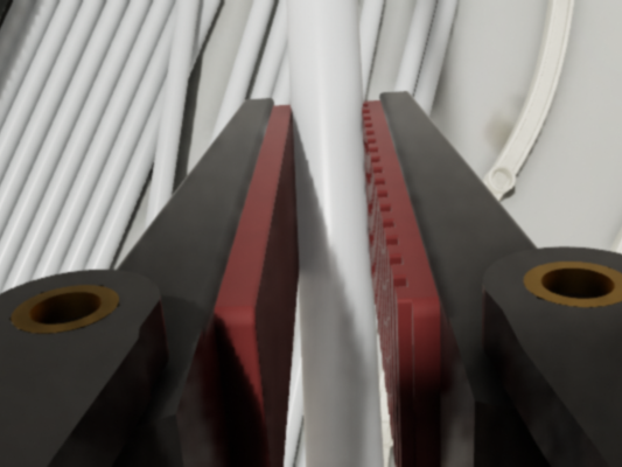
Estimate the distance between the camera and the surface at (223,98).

429 mm

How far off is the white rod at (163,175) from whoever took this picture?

403 mm

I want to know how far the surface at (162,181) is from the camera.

402 mm

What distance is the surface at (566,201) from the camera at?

437 mm

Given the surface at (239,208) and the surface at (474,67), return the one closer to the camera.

The surface at (239,208)

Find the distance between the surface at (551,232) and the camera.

433 mm

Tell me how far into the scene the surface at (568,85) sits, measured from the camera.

449 mm

